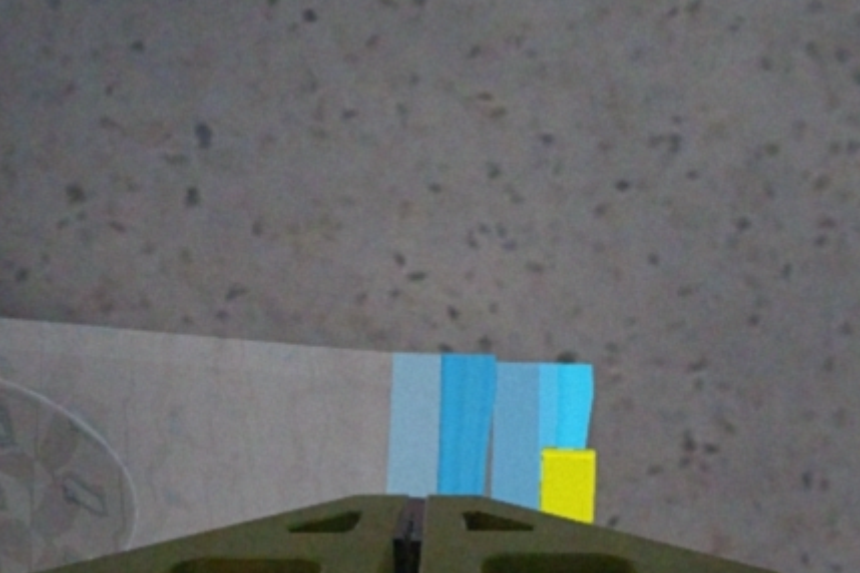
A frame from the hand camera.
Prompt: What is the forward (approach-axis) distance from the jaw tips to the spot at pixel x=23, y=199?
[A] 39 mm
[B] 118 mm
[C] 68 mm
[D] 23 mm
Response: [B]

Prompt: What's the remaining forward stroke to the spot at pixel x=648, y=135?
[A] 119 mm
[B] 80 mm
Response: [A]

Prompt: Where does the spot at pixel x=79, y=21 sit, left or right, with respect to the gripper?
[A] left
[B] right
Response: [A]

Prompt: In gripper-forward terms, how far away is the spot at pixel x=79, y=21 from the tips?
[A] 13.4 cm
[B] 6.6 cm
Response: [A]

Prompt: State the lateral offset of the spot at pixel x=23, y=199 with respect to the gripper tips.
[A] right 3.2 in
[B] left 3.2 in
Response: [B]

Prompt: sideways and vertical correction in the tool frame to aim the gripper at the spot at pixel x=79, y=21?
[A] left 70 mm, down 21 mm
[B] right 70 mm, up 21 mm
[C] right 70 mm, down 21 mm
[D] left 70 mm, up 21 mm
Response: [D]

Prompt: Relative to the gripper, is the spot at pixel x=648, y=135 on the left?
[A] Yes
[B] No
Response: [B]

